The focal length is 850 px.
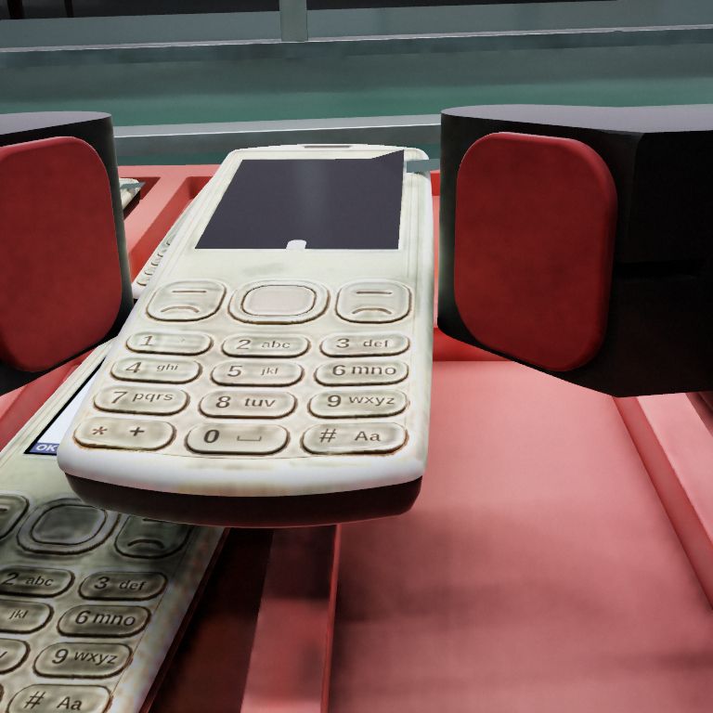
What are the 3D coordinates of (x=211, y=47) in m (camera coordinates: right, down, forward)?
(-0.152, -0.323, 0.884)

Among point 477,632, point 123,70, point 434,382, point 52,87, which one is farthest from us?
point 123,70

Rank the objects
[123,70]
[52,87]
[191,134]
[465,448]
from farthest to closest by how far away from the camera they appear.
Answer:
[123,70]
[52,87]
[191,134]
[465,448]

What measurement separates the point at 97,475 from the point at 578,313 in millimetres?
71

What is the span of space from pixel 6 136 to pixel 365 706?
104 mm

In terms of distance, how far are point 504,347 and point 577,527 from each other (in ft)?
0.193

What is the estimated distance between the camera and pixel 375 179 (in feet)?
0.656

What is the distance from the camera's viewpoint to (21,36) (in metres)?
1.089

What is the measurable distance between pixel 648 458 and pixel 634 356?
78 mm

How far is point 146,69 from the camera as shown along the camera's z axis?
0.847 meters

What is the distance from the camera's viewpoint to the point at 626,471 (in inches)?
7.59

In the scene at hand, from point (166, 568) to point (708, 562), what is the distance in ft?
0.322

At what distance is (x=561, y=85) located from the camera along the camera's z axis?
0.711 meters

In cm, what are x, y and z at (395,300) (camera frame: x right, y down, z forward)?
(0.7, -1.0, 14.8)

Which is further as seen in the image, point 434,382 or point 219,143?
point 219,143

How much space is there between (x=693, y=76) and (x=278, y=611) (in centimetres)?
72.8

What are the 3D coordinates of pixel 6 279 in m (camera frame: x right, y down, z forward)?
(-0.051, -0.011, 0.123)

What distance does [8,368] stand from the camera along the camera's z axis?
0.129 metres

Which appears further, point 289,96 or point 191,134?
point 289,96

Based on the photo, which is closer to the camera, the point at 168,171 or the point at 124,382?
the point at 124,382

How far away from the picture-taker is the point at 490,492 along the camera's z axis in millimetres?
187

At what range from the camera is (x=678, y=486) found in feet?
0.564

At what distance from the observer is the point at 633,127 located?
11.6 cm
